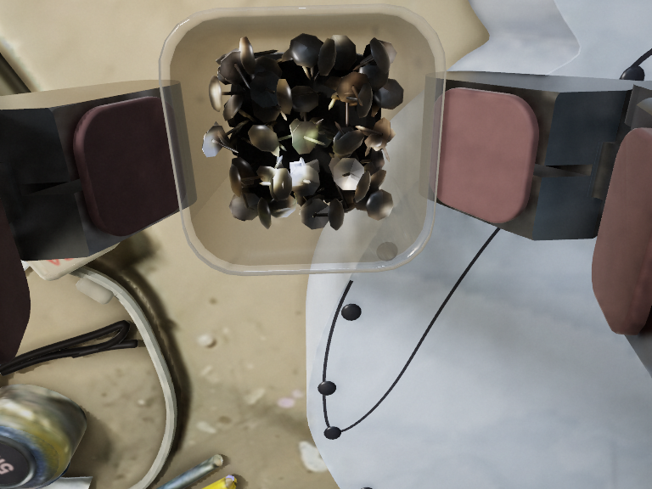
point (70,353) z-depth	0.34 m.
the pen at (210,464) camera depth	0.39 m.
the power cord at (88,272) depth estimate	0.31 m.
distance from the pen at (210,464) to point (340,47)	0.36 m.
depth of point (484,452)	0.27 m.
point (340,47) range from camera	0.13 m.
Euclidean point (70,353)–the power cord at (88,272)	0.08 m.
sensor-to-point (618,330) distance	0.07 m.
